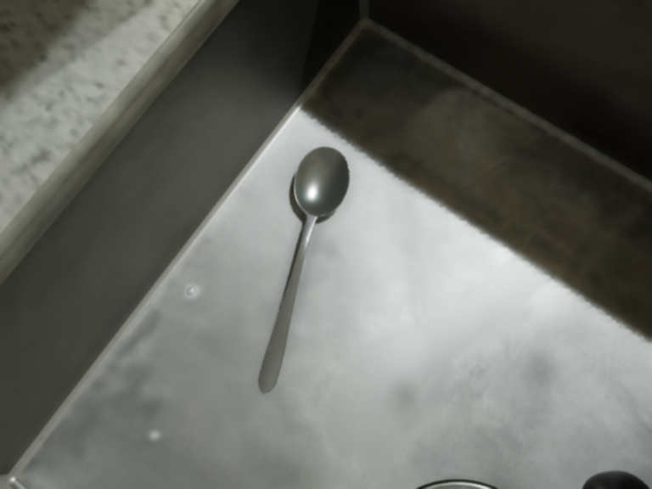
In terms of depth, which comes first from the camera: point <270, 65> or point <390, 138>?
Answer:
Point <270, 65>
how about the spoon at <329, 188>, is it farther than 210 millimetres from the camera
Reply YES or NO.
Answer:
YES
Check which of point <317, 477> and point <429, 75> is farther from the camera.
Answer:
Point <429, 75>
Using depth, how far is the spoon at <329, 188> from point <317, 477>? [mm] Spell it out.
Answer:
One hundred eighty-two millimetres
Which is farther out, point <2, 120> or point <123, 390>?
Answer:
Point <123, 390>
camera to point <395, 210> distance pls
[mm] Spell it out.
Answer:
Three hundred ninety-seven millimetres
